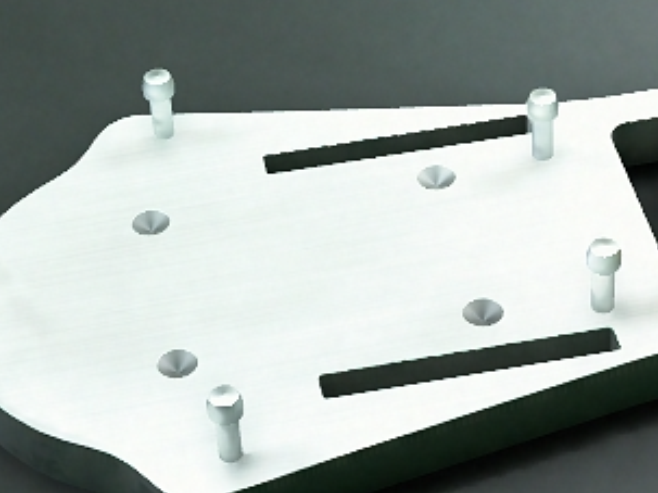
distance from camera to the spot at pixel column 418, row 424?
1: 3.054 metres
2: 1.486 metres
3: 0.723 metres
3

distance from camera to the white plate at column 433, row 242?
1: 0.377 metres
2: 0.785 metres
2

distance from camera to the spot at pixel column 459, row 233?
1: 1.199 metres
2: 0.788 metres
2

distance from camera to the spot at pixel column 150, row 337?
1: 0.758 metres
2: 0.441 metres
1

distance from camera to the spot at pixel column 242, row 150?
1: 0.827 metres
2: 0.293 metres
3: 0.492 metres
1

